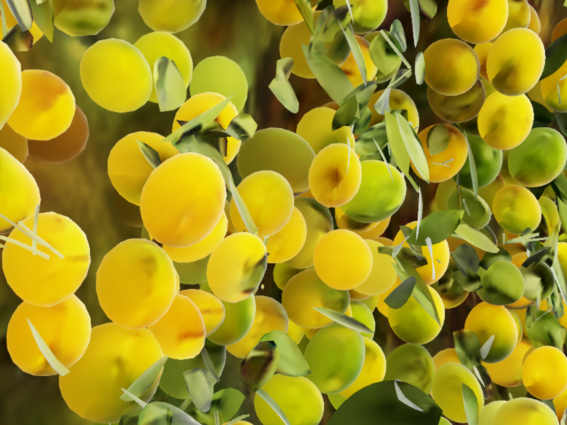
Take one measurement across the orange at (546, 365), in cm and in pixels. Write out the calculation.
True span ~ 5.3 cm
Opposite edges: (546, 345), (546, 399)
Apparent span = 399 - 345 = 54 px
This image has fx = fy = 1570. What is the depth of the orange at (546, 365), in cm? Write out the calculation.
Depth = focal length * true span / apparent span = 1570 * 5.3 / 54 = 154.1 cm
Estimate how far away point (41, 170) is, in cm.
116.7
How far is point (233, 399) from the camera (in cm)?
123.8
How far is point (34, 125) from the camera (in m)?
1.076
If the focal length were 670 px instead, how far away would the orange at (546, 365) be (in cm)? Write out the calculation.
Depth = focal length * true span / apparent span = 670 * 5.3 / 54 = 65.8 cm
